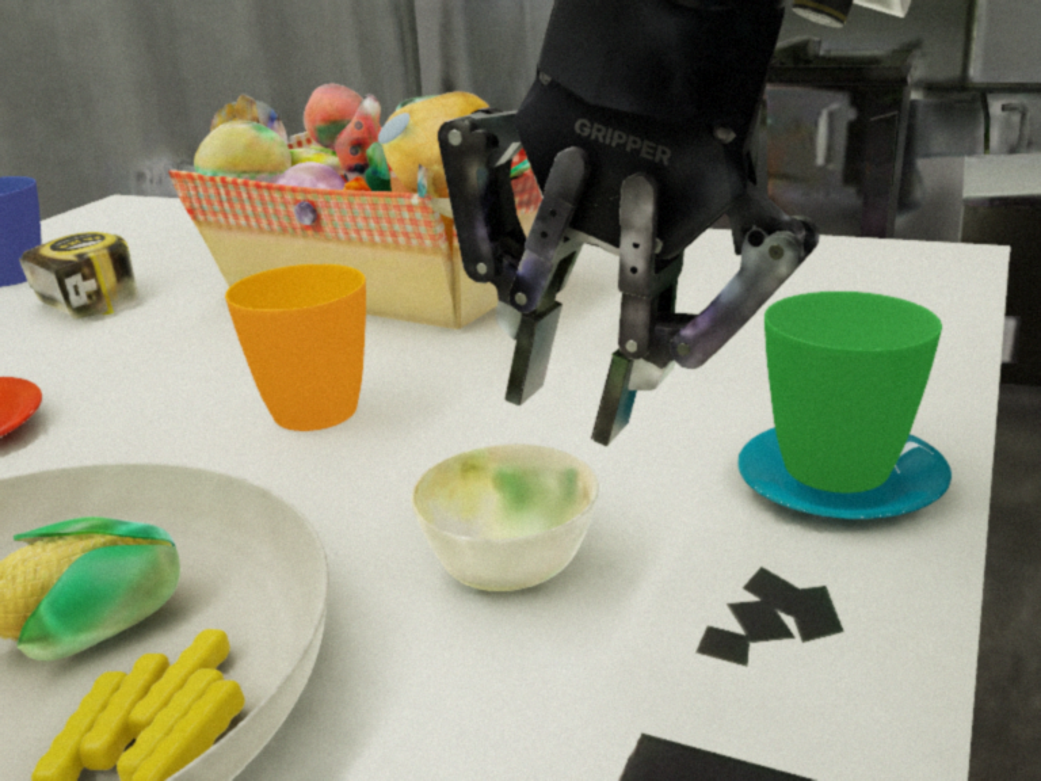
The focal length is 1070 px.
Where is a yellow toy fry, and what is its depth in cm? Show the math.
Position in the image: (206, 643)
Opposite edges: (130, 727), (224, 633)
Size in pixels = √((224 - 130)² + (727 - 633)²) = 133 px
Physical size ≈ 5.2 cm
Depth = focal length × physical size / size in pixels = 1070 × 5.2 / 133 = 41.8 cm
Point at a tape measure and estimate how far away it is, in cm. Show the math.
Position in the image: (77, 275)
Opposite edges: (31, 288), (132, 264)
Size in pixels = √((132 - 31)² + (288 - 264)²) = 104 px
Physical size ≈ 8.2 cm
Depth = focal length × physical size / size in pixels = 1070 × 8.2 / 104 = 84.4 cm
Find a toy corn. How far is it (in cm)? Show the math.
Position in the image: (63, 571)
Opposite edges: (90, 516), (90, 646)
Size in pixels = 646 - 516 = 130 px
Physical size ≈ 5.2 cm
Depth = focal length × physical size / size in pixels = 1070 × 5.2 / 130 = 42.8 cm
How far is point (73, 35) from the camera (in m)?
1.477
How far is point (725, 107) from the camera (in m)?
0.321
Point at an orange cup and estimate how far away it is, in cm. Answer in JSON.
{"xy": [290, 365], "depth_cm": 58.3}
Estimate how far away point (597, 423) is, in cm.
39.5
